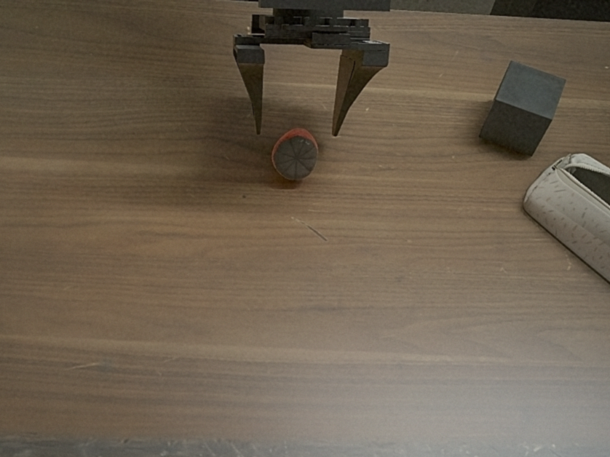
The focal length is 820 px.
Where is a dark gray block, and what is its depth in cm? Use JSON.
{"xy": [519, 88], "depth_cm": 73.4}
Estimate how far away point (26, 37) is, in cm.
80.5
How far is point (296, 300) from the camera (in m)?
0.68
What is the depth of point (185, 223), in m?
0.71
